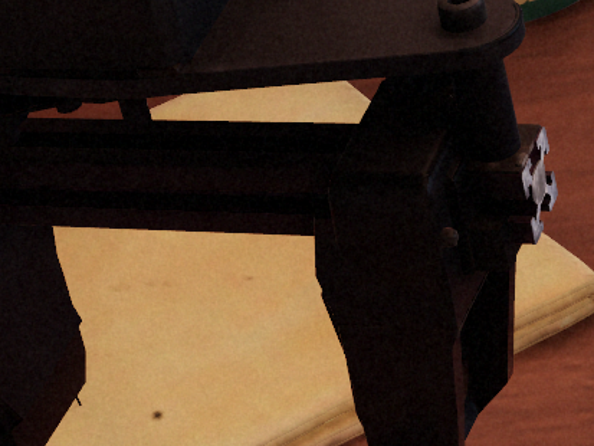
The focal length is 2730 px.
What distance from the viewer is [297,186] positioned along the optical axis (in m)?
0.326

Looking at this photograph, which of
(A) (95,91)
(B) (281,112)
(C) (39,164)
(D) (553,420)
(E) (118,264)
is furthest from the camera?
(B) (281,112)

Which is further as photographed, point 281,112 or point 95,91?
point 281,112

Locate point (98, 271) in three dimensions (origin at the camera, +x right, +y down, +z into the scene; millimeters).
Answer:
(-38, 9, 519)

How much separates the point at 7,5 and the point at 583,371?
0.204 m

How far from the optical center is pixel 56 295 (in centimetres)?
37.0

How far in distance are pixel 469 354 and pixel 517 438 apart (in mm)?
133

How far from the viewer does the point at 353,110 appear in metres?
0.554

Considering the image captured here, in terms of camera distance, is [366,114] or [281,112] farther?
[281,112]

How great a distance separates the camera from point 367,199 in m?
0.313

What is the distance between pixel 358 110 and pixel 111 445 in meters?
0.105

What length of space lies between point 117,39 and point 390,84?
0.032m

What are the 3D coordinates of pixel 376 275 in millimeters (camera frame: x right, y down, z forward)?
(9, 6, 320)

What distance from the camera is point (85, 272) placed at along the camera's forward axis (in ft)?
1.705

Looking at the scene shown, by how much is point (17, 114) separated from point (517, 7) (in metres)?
0.062

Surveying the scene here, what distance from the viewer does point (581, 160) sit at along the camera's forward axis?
54.4 cm

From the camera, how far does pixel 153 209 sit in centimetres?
33.7

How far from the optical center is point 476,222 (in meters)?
0.319

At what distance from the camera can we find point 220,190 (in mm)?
331

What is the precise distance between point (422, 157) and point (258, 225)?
2.8 centimetres

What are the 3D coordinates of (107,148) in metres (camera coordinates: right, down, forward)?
(-0.023, -0.009, 0.338)

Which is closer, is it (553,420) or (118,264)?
(553,420)

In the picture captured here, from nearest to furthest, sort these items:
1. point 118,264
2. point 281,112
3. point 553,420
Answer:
point 553,420
point 118,264
point 281,112
